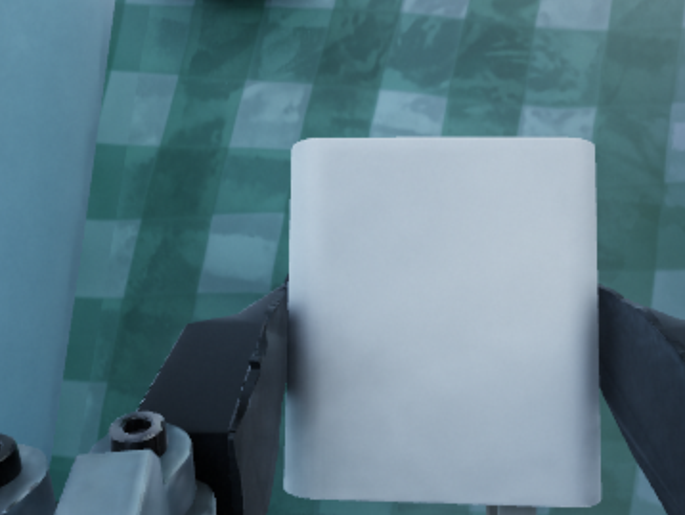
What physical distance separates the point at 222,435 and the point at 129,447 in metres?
0.01

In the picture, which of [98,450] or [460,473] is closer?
[98,450]

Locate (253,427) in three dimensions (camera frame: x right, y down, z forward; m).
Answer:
(-0.011, 0.021, 0.081)

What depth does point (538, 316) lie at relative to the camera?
10.7cm

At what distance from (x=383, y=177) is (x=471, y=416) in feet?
0.14

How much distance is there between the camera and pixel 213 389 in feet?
0.25

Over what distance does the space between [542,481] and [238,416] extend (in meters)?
0.06

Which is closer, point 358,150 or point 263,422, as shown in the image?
point 263,422

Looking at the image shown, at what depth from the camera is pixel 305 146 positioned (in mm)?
113

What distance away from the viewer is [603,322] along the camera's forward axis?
0.11 meters

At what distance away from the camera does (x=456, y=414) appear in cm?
10.6

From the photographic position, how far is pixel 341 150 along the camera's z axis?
112 millimetres

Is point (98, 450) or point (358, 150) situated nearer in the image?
point (98, 450)

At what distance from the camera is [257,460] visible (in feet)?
0.27

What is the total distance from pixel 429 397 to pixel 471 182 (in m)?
0.04

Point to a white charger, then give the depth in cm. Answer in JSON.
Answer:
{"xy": [414, 265], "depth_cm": 10.9}

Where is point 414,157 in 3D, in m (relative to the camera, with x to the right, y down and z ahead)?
(0.012, -0.016, 0.111)

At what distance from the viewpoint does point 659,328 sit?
0.295 ft
